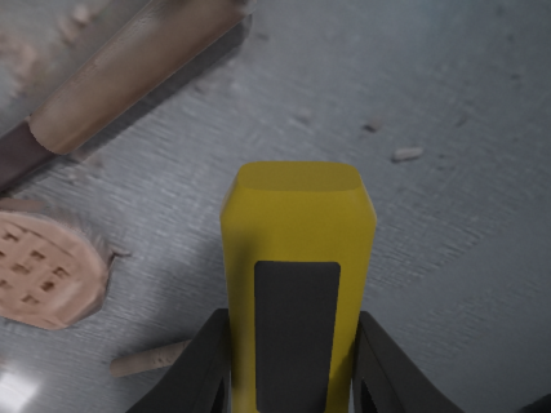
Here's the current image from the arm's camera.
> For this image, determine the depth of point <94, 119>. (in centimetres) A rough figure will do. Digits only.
21
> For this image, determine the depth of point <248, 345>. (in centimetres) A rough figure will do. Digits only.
10
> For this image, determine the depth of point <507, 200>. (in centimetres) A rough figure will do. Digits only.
25
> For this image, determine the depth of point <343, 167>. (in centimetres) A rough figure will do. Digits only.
9
